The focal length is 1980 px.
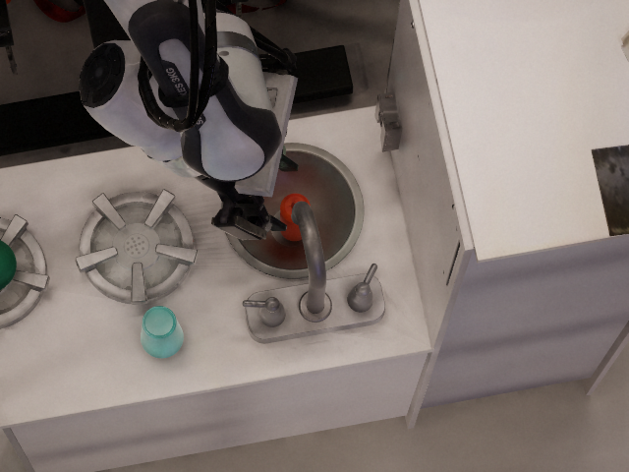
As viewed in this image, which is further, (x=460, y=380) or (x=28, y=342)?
(x=460, y=380)

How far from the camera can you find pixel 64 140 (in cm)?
275.2

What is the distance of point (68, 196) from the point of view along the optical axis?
2.29 meters

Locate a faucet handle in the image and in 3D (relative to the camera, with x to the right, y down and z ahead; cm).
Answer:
(358,297), at (4.9, 6.9, 221.0)

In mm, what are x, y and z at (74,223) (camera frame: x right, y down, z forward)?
(-277, -14, 2278)

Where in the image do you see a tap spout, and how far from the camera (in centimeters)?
(314, 252), 210.8 centimeters

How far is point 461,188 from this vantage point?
1.90m

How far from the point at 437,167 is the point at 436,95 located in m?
0.08

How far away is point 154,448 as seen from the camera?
251.5 cm

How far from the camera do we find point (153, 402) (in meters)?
2.27

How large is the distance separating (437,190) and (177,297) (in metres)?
0.40

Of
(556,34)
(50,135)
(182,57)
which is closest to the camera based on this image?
(182,57)

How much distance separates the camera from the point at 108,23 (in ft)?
8.00

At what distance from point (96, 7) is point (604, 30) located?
0.71 m

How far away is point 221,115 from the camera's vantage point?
1.90m

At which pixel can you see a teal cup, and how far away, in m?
[163,321], 2.178 m

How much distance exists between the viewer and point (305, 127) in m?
2.32

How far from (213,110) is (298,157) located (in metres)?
0.44

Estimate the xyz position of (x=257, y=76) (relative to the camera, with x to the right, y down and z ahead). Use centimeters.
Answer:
(-5.6, -15.9, 197.0)

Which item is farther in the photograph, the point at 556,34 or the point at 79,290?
the point at 79,290
